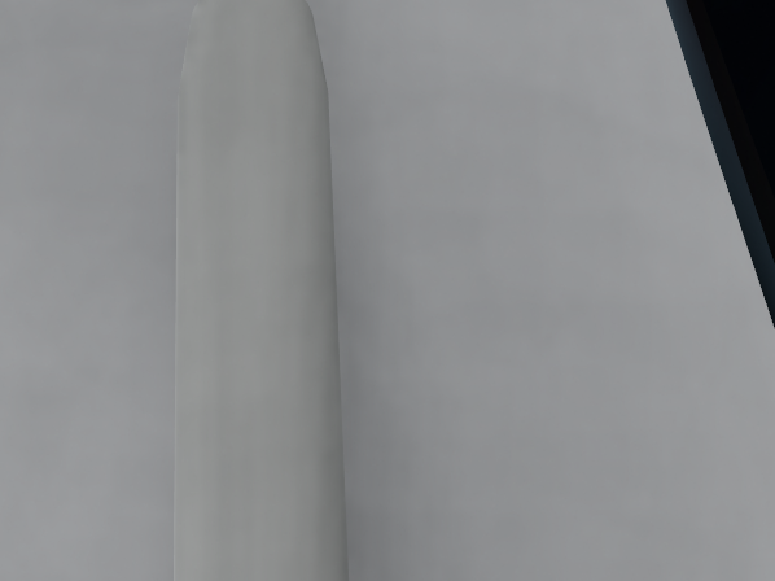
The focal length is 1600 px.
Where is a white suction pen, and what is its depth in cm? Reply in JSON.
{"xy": [248, 317], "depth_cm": 11.1}
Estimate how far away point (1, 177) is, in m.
0.177
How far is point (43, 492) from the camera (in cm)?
16.2
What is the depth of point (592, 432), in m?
0.167
